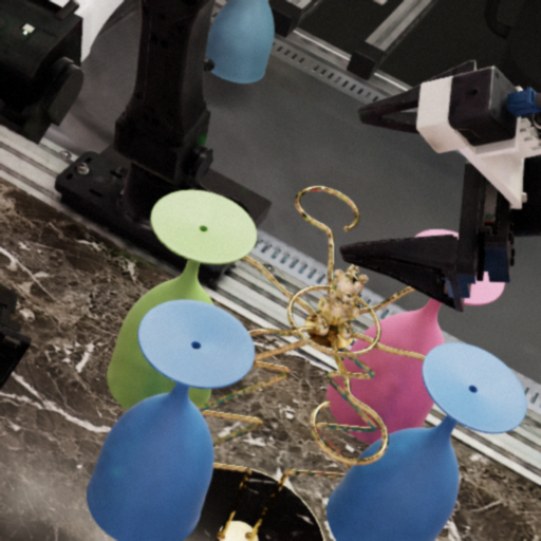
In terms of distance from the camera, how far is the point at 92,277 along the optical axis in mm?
1239

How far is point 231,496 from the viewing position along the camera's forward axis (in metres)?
1.067

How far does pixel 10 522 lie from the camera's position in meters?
1.012

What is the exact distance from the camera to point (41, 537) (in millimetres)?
1010

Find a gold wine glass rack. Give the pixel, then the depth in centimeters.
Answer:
[318,328], 84.2 centimeters

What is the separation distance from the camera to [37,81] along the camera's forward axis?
0.786m

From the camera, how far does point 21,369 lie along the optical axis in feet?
3.706

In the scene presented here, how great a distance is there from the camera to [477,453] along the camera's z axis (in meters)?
1.210

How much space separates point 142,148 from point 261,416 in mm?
277

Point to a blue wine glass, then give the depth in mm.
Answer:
[388,500], 864 mm

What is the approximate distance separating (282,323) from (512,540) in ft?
1.019

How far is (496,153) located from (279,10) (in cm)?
99.9

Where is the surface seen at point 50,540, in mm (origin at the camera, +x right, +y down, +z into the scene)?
(-178, 218, 1010)

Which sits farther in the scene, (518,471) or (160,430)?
(518,471)

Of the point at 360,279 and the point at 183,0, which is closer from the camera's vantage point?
the point at 360,279

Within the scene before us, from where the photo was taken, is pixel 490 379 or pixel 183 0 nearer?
pixel 490 379

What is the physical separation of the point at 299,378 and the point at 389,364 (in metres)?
0.280

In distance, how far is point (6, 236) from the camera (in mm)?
1248

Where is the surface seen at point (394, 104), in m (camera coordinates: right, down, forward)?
(0.077, -0.104, 0.778)
